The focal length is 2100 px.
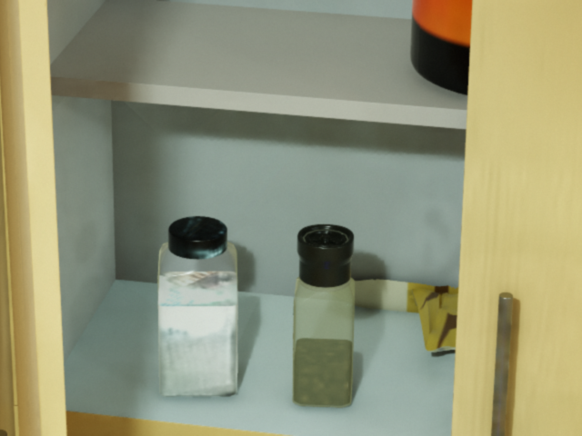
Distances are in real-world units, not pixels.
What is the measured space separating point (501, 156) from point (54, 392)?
0.464 m

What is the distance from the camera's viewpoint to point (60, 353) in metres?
1.476

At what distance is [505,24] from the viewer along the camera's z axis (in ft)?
5.569

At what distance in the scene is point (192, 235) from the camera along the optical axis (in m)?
1.927

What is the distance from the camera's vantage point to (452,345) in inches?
79.93

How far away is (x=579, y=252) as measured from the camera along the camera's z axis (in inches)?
69.58

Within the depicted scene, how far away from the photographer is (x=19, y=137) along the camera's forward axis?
1.496m

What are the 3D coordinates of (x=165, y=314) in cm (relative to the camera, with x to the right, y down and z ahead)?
(-11.6, 9.0, 193.9)

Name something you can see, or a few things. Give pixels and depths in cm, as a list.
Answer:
- cabinet door (32, 193): 142.2 cm

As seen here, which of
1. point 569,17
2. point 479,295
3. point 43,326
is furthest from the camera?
point 479,295

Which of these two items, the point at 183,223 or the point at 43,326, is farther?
the point at 183,223

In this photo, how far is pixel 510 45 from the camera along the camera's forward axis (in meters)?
1.704

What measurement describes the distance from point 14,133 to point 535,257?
46.9cm

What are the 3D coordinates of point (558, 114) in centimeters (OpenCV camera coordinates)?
(22.0, -8.5, 172.1)

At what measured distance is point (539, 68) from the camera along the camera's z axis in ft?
5.601

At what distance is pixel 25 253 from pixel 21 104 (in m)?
0.159

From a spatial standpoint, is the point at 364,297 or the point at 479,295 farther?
the point at 364,297

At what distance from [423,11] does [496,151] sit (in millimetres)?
171
